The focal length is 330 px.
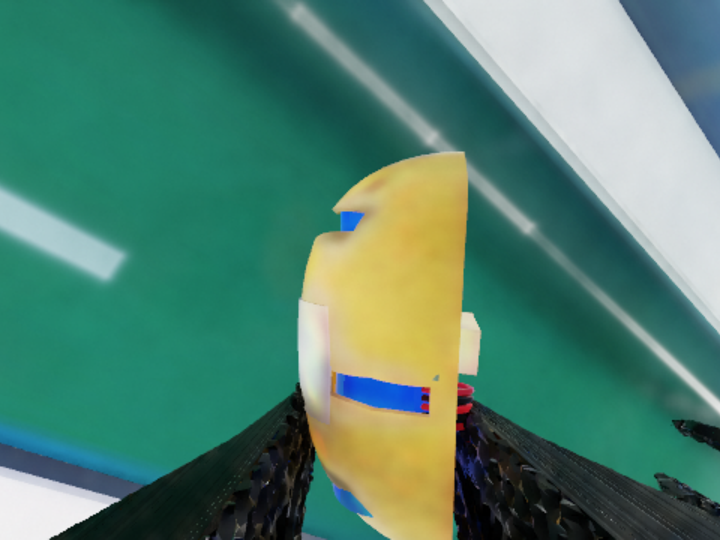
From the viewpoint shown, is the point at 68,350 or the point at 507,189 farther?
the point at 507,189

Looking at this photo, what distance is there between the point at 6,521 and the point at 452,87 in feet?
0.934

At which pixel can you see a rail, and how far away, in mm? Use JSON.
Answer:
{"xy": [651, 141], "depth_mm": 226}

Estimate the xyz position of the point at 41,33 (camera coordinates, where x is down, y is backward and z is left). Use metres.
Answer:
(-0.090, -0.125, 0.122)

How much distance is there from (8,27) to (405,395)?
19.0 centimetres

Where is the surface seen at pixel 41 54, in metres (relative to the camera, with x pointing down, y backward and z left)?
(-0.083, -0.126, 0.122)

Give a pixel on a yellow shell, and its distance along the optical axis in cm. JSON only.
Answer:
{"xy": [387, 249], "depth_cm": 6.2}

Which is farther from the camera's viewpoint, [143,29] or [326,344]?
[143,29]

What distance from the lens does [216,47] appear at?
0.144 metres

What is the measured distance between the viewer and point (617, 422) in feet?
0.889

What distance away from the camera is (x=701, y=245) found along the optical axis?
25.9 cm

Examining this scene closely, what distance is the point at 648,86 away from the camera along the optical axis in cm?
21.8

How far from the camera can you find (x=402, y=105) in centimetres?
17.6

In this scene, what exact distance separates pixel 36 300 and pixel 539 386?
29.0 centimetres

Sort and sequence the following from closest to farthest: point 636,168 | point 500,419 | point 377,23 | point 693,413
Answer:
point 500,419 → point 377,23 → point 636,168 → point 693,413

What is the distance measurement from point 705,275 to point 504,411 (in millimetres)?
206

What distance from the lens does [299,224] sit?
0.545 ft

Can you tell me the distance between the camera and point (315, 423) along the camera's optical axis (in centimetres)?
7.5

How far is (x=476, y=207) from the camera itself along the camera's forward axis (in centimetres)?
19.9
